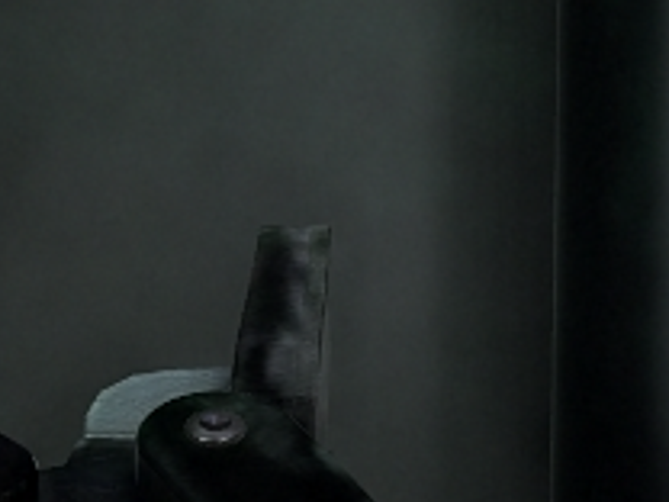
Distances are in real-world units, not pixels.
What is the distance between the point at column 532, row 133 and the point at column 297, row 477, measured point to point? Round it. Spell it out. nine centimetres
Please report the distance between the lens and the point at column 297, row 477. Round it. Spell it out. twelve centimetres
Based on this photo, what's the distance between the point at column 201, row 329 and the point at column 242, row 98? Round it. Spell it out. three centimetres
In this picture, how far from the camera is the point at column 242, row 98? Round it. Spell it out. twenty centimetres
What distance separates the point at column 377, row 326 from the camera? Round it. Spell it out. twenty centimetres
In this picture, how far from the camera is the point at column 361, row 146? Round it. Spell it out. twenty centimetres
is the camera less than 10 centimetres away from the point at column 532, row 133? nope
